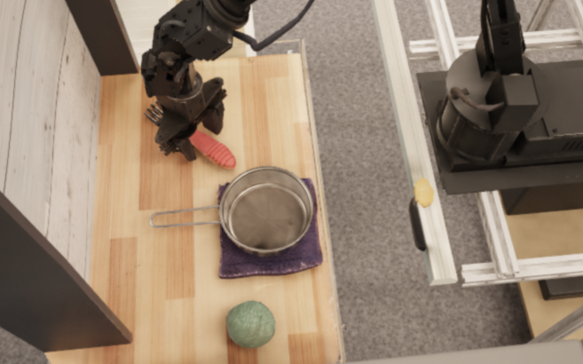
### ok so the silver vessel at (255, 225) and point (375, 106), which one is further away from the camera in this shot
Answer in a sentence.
Of the silver vessel at (255, 225) and point (375, 106), the one farther from the camera is point (375, 106).

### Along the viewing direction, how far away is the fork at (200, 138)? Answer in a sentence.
The distance from the camera to the fork at (200, 138) comes out to 69.9 centimetres.

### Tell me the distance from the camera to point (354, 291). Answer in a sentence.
Along the camera's viewing axis, point (354, 291) is 124.8 centimetres out.

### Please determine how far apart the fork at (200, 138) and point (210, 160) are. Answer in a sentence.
The 3D distance between the fork at (200, 138) and point (210, 160) comes to 2.9 centimetres.

